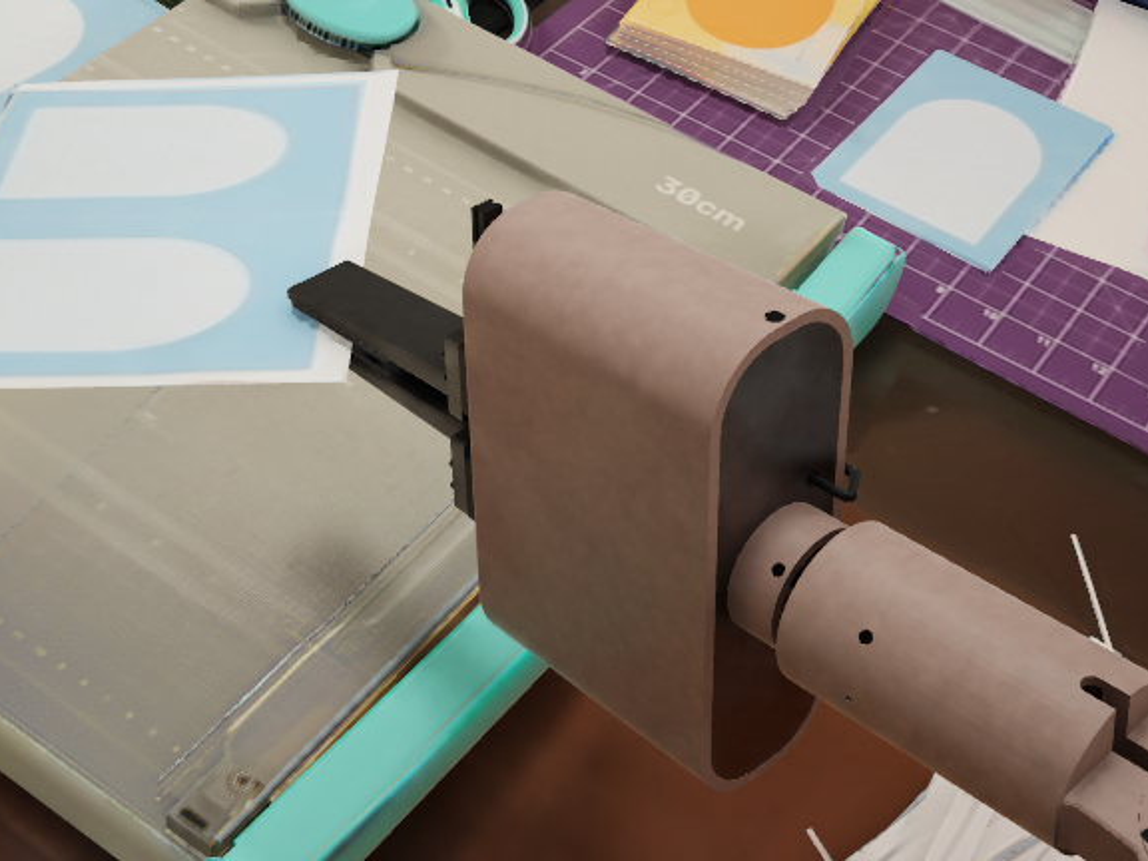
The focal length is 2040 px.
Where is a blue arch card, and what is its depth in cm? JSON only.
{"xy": [939, 152], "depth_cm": 96.0}
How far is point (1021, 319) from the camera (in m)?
0.887
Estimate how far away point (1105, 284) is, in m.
0.908
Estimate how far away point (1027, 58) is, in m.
1.024
